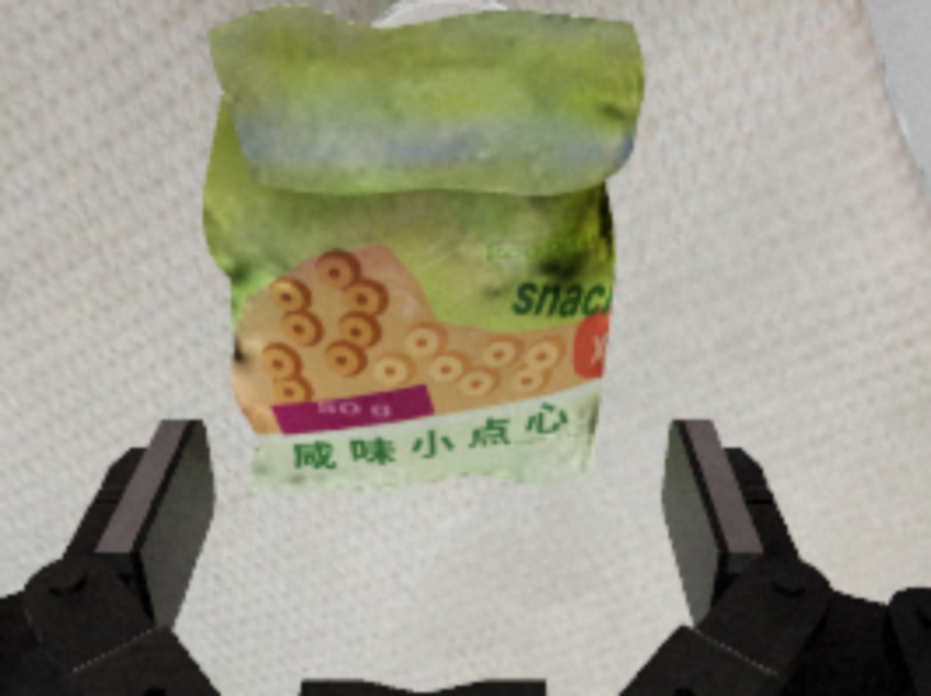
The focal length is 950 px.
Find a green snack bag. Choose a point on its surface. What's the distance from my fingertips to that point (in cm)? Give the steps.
Where the fingertips would meet: pixel (438, 440), depth ≈ 18.3 cm
Green snack bag: pixel (390, 361), depth ≈ 21.3 cm
Forward = object depth − fingertip depth = 21.3 − 18.3 = 3.0 cm
Right of the fingertips ≈ -1.2 cm
Down from the fingertips ≈ -1.4 cm
Distance = √(forward² + right² + down²) = √(3.0² + (-1.2)² + (-1.4)²) = 3.5 cm
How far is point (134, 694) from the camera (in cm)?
11.0
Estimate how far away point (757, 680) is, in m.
0.112
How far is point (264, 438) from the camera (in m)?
0.231
